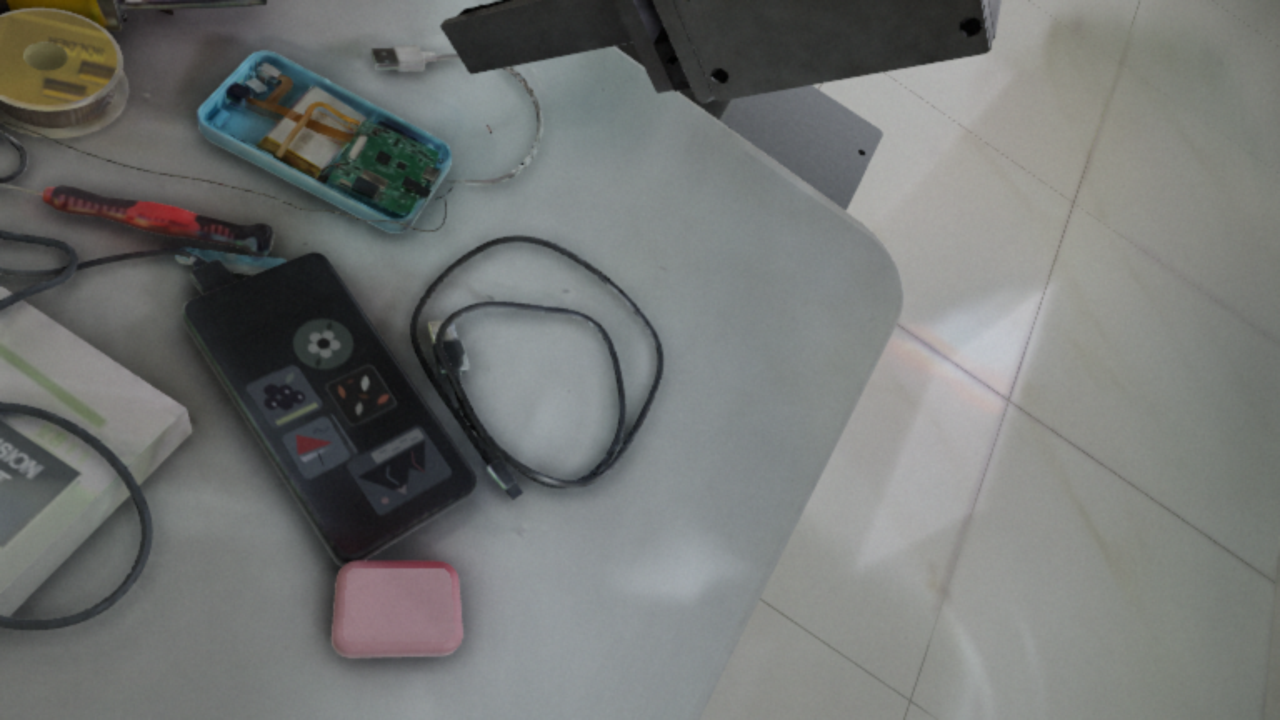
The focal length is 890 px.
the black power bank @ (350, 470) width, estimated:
2.8 inches.
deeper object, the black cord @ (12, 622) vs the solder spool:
The solder spool.
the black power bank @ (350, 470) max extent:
5.6 inches.
